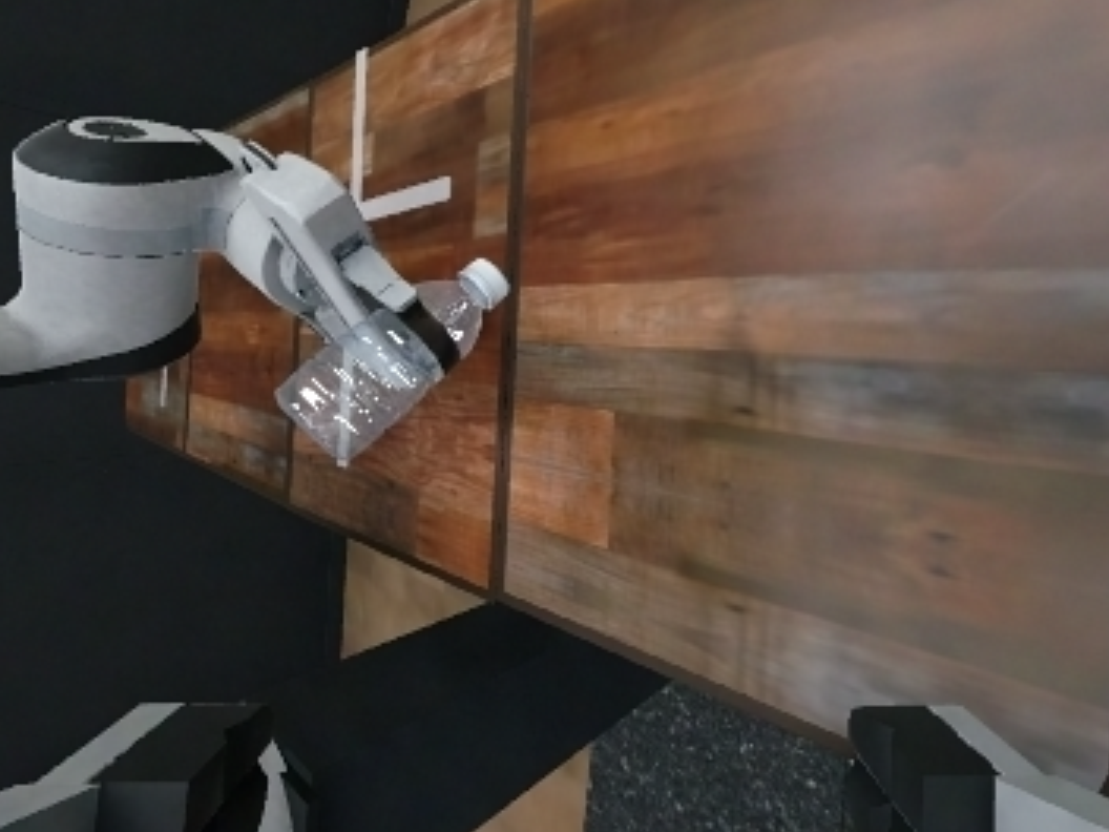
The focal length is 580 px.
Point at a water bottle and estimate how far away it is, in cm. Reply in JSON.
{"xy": [445, 329], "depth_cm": 37.0}
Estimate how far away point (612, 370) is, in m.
0.462
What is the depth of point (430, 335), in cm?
36.4
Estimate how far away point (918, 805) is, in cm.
6.6
